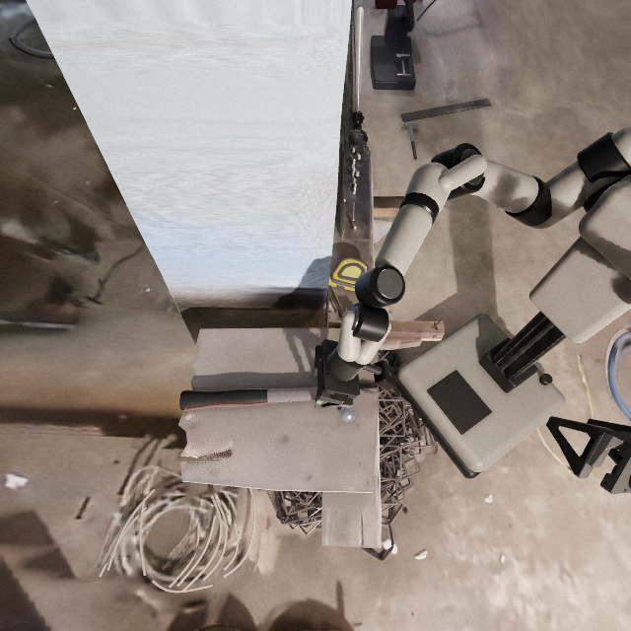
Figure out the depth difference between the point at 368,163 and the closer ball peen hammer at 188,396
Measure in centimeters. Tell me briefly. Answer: Roughly 27.3 cm.
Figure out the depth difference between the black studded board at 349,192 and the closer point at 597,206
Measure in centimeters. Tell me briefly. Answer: Roughly 26.2 cm.
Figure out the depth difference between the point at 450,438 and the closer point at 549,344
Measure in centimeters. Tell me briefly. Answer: Roughly 30.3 cm.
